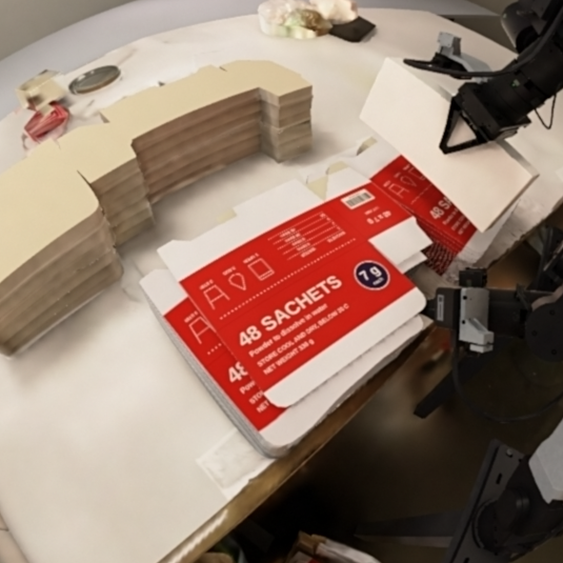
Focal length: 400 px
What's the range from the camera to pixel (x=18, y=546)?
340 millimetres.
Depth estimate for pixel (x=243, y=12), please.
About 1326 millimetres.
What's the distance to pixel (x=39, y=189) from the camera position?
Close to 499 millimetres.
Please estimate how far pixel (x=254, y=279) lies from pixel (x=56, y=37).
1753 millimetres
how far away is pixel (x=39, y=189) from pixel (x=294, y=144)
approx 427 millimetres
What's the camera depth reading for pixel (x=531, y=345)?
It's about 315 millimetres away.
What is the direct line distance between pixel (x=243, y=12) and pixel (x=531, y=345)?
Estimated: 1553 millimetres.
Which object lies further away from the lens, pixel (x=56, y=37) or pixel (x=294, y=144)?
Pixel (x=56, y=37) is further away.
